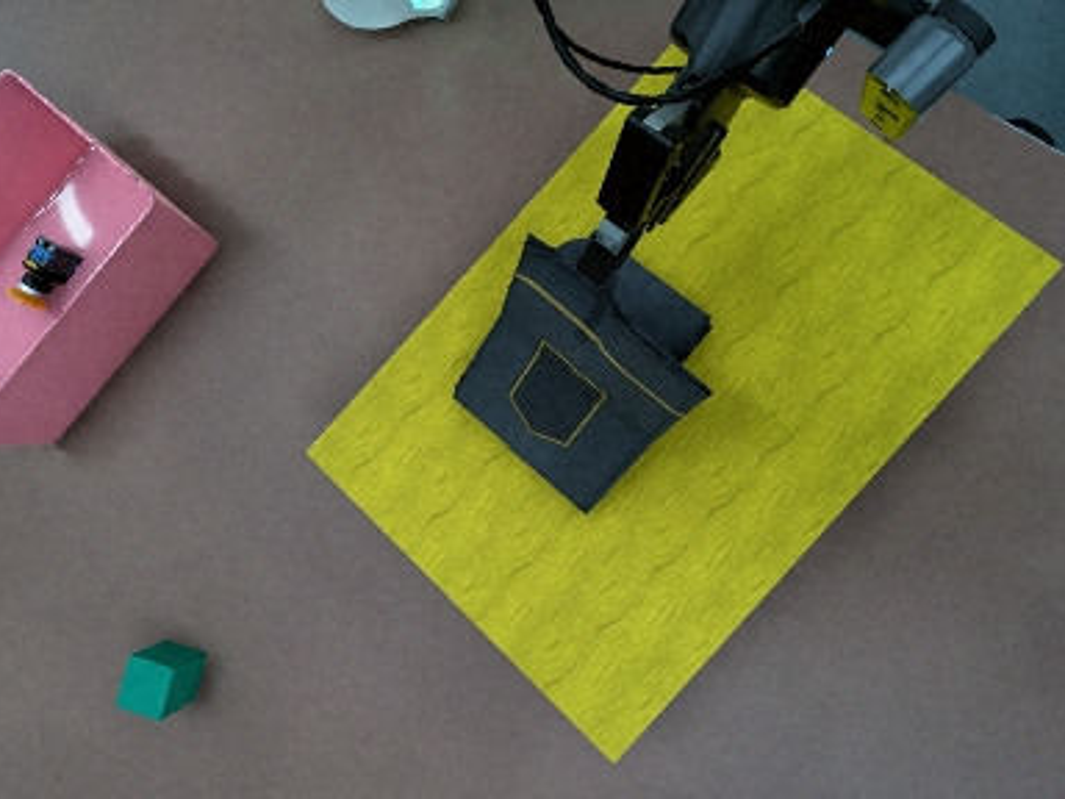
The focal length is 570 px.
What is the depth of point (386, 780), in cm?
54.9
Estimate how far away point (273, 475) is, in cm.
60.1
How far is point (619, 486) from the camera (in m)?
0.468
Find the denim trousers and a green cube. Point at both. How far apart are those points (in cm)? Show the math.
Denim trousers: at (625, 370), depth ≈ 37.8 cm
Green cube: at (165, 681), depth ≈ 53.8 cm
Offset across the image ≈ 49.3 cm
Depth offset = 53.8 - 37.8 = 16.0 cm
Distance = √(offset across the image² + depth offset²) = √(49.3² + 16.0²) = 51.8 cm
